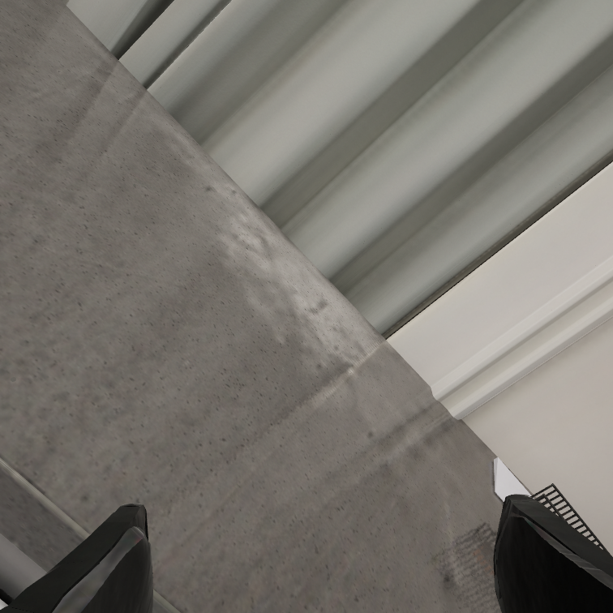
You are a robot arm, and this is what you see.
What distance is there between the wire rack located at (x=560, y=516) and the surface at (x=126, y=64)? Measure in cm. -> 82.4 cm
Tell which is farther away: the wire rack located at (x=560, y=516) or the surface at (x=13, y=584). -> the wire rack located at (x=560, y=516)
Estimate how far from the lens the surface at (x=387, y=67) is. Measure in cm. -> 74.1 cm
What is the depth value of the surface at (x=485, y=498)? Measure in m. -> 0.734 m
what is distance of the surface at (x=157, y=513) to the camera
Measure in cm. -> 31.3 cm
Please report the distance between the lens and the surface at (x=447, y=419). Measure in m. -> 0.835 m
